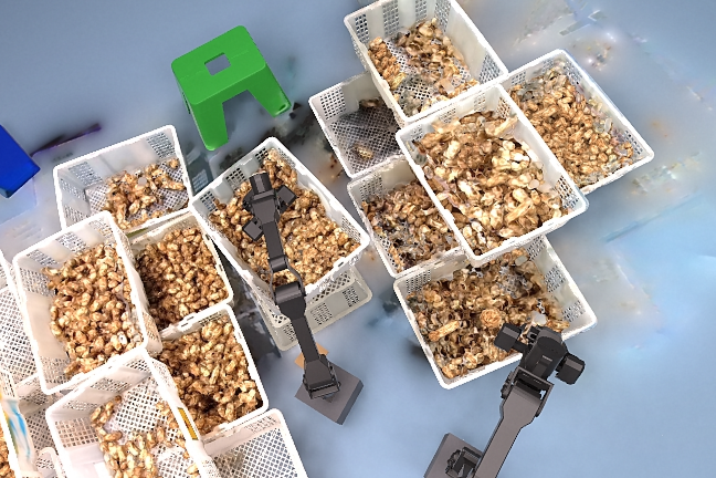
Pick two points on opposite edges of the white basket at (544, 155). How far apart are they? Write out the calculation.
Real size ≈ 36.2 cm
Edges: (435, 206), (543, 139)
Apparent size = √((543 - 435)² + (206 - 139)²) = 127 px
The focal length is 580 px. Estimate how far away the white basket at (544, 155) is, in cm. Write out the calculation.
Depth = focal length · real size / apparent size = 580 · 36.2 / 127 = 165.3 cm
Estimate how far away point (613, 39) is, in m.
2.105
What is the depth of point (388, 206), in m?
2.001
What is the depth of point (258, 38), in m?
2.385
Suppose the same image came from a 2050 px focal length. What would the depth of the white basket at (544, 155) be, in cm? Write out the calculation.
Depth = focal length · real size / apparent size = 2050 · 36.2 / 127 = 584.3 cm
